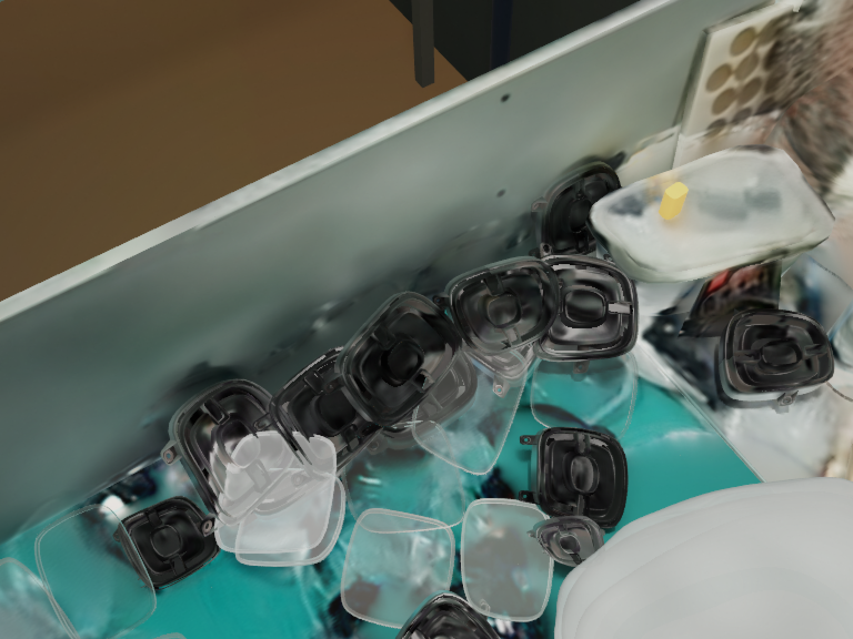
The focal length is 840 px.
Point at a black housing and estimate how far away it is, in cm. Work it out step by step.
Position in the image: (805, 358)
Endpoints: (718, 357), (834, 357)
Apparent size = 834 - 718 = 116 px
True size ≈ 12.7 cm
Distance = focal length · true size / apparent size = 840 · 12.7 / 116 = 92.0 cm
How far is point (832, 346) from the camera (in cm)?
98.9
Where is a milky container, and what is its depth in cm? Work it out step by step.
Position in the image: (662, 219)
Endpoints: (615, 264), (814, 189)
Apparent size = √((814 - 615)² + (264 - 189)²) = 213 px
True size ≈ 25.6 cm
Distance = focal length · true size / apparent size = 840 · 25.6 / 213 = 101.0 cm
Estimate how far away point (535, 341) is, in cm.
99.2
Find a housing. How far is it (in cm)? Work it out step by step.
Position in the image: (522, 305)
Endpoints: (460, 336), (550, 266)
Apparent size = √((550 - 460)² + (336 - 266)²) = 114 px
True size ≈ 12.9 cm
Distance = focal length · true size / apparent size = 840 · 12.9 / 114 = 95.1 cm
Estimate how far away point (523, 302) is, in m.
0.972
